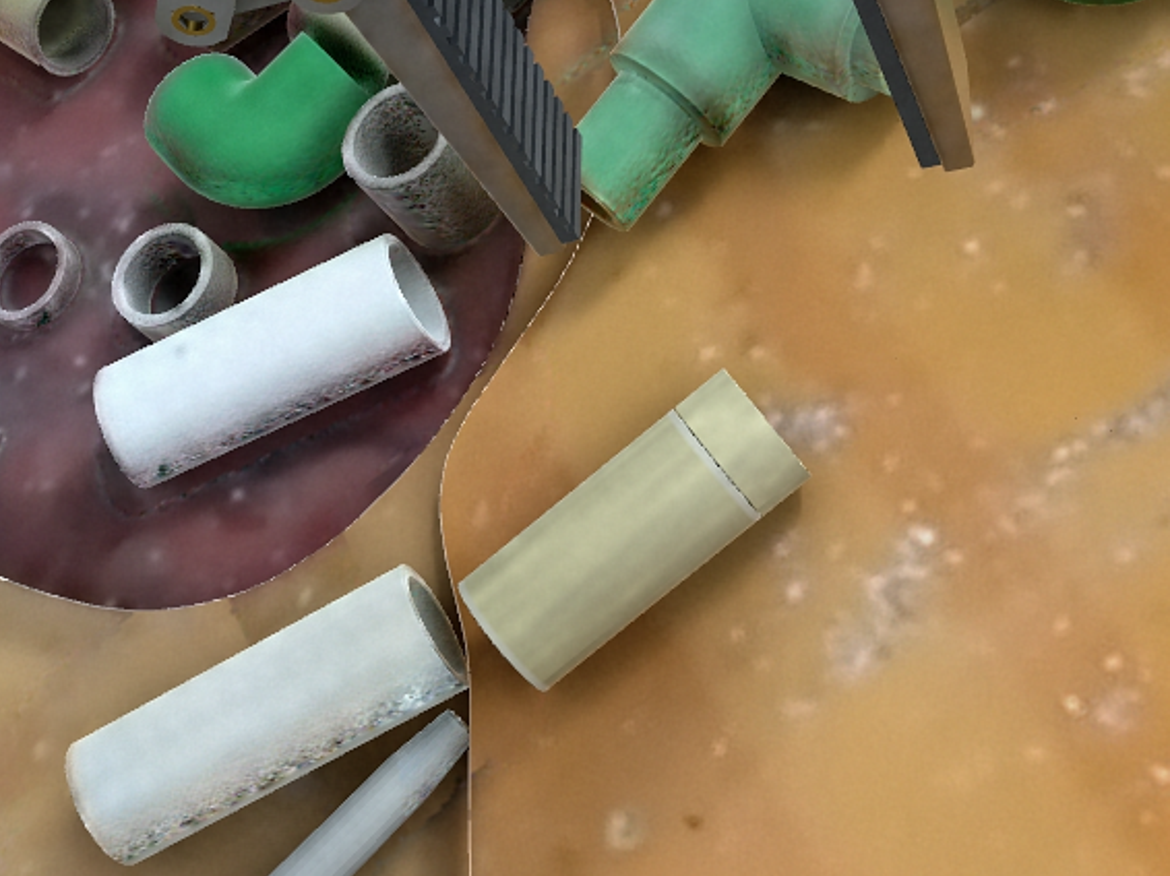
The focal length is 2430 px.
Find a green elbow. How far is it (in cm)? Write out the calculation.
Pixel: (313, 106)
Edge pixels: (191, 187), (326, 53)
Size in pixels = √((326 − 191)² + (187 − 53)²) = 190 px
True size ≈ 4.2 cm
Depth = focal length × true size ÷ size in pixels = 2430 × 4.2 ÷ 190 = 53.7 cm
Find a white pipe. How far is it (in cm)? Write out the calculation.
Pixel: (335, 649)
Edge pixels: (78, 814), (448, 619)
Size in pixels = √((448 − 78)² + (814 − 619)²) = 418 px
True size ≈ 7.7 cm
Depth = focal length × true size ÷ size in pixels = 2430 × 7.7 ÷ 418 = 44.8 cm
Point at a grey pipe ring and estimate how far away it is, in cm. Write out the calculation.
Pixel: (156, 261)
Edge pixels: (116, 303), (224, 252)
Size in pixels = √((224 − 116)² + (303 − 252)²) = 119 px
True size ≈ 2.6 cm
Depth = focal length × true size ÷ size in pixels = 2430 × 2.6 ÷ 119 = 53.1 cm
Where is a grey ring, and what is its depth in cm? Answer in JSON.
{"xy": [65, 282], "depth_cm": 53.8}
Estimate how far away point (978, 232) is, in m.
0.435
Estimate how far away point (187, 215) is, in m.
0.538
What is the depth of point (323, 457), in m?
0.496
